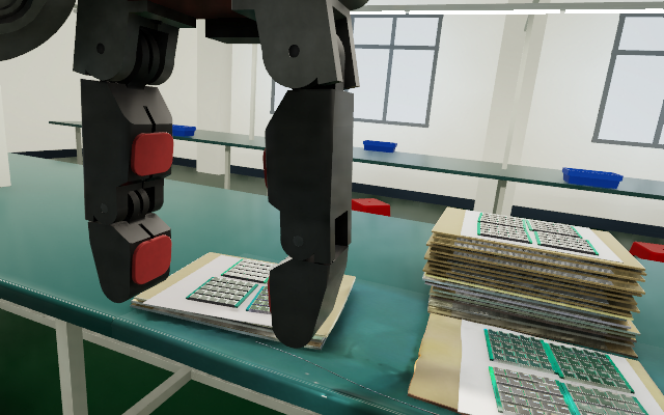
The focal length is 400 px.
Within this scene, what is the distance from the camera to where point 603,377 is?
63.8 cm

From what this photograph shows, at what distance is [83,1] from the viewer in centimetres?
22.8

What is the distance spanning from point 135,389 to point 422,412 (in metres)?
1.482

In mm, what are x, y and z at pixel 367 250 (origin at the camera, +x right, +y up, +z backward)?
(105, -126, -1181)

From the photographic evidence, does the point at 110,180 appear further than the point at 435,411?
No

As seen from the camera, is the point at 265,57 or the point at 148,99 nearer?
the point at 265,57

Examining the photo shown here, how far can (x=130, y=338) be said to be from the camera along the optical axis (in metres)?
0.694

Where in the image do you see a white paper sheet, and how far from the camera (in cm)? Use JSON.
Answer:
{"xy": [470, 381], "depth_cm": 61.0}

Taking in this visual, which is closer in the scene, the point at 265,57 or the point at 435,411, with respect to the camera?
the point at 265,57

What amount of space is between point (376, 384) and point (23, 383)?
1697 millimetres

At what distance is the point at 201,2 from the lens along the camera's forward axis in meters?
0.213

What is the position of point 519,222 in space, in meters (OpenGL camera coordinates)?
(0.435, -0.035, -0.940)

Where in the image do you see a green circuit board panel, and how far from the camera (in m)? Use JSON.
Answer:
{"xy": [526, 358], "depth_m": 0.672}

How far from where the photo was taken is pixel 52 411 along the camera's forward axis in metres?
1.479

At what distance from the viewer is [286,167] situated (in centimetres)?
20.8

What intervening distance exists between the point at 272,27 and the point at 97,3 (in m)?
0.110

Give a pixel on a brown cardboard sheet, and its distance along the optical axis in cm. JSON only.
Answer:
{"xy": [443, 336], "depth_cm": 73.4}

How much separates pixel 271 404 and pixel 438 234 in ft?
2.943

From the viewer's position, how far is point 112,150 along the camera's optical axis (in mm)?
243

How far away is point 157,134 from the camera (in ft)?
0.840
